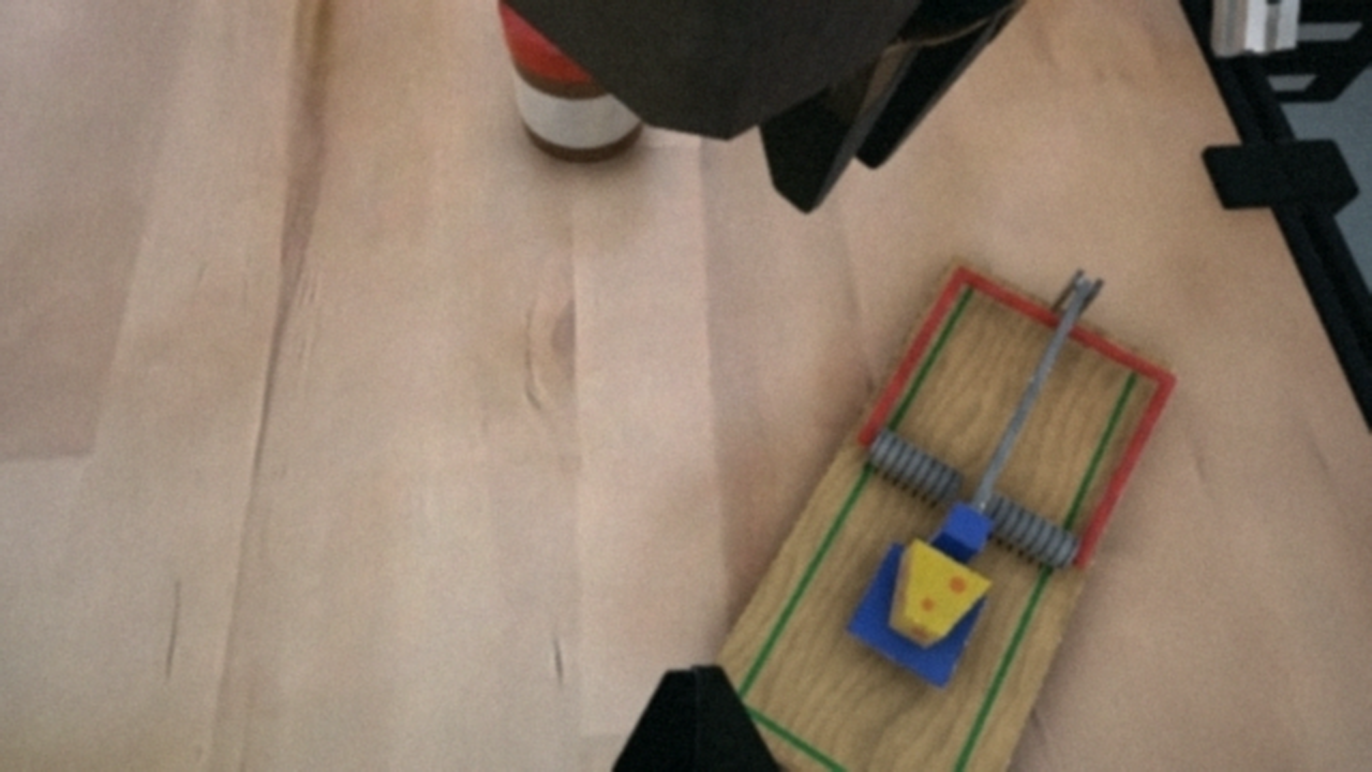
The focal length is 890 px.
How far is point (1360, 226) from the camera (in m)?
1.36
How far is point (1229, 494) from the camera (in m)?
0.26
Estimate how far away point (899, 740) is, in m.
0.22
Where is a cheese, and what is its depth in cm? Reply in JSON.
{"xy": [940, 577], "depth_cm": 20.8}
